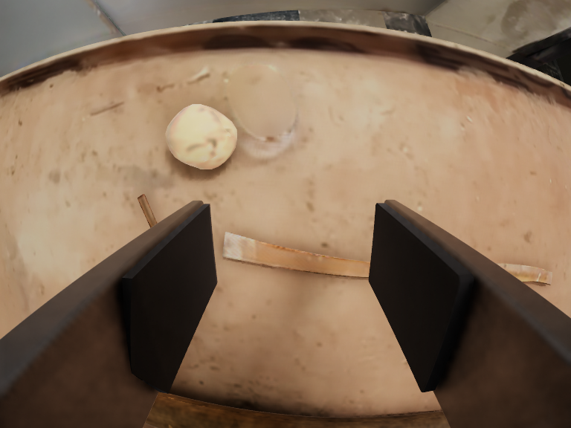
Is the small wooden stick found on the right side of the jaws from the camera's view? no
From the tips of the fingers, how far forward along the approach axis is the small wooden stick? 2.2 inches
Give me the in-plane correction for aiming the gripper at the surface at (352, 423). 1.4 inches right, 4.4 inches down
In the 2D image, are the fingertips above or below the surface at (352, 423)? above
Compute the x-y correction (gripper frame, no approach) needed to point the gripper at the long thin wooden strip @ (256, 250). 0.7 inches left, 0.8 inches down
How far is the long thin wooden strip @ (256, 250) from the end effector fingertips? 2.1 inches
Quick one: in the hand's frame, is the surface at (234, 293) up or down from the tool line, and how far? 1.8 inches down
